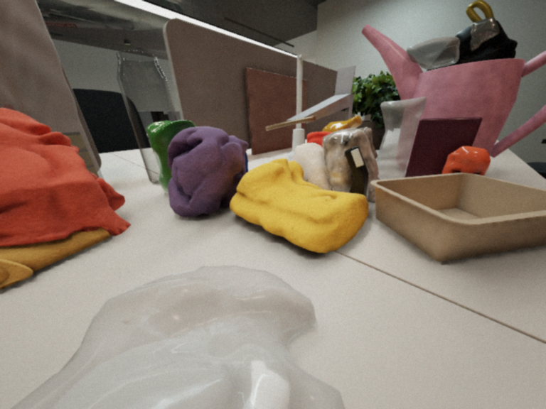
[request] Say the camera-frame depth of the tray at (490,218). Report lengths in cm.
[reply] 13.2 centimetres
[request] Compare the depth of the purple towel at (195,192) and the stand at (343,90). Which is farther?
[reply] the stand
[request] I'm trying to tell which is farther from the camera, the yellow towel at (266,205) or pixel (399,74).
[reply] pixel (399,74)
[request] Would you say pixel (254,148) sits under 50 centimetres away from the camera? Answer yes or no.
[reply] no
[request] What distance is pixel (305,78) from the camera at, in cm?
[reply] 82.2 centimetres
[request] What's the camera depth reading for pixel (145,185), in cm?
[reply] 39.0 centimetres
